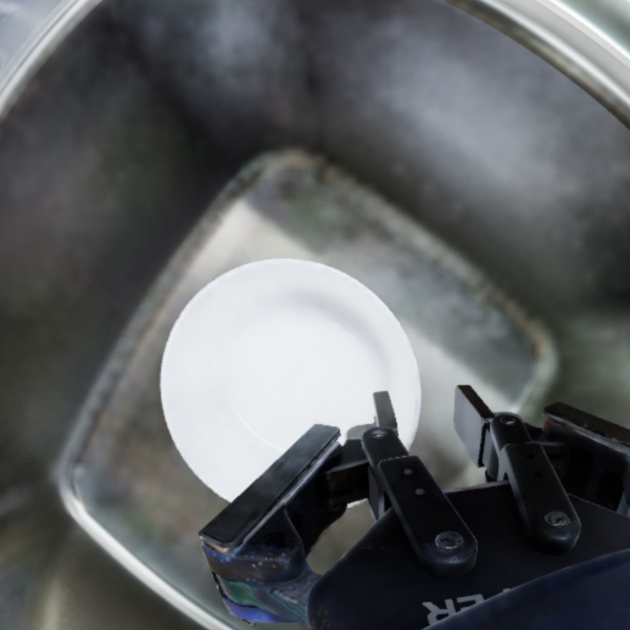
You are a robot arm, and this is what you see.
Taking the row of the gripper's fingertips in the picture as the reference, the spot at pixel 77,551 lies below it.
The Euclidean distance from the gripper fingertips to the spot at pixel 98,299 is 195 millimetres.
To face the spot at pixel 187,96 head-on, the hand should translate 114 millimetres left and 152 millimetres up.
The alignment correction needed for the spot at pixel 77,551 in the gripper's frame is 258 millimetres left and 155 millimetres down.
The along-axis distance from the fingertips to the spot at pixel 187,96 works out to 21 millimetres.
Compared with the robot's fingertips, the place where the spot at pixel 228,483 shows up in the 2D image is lower.
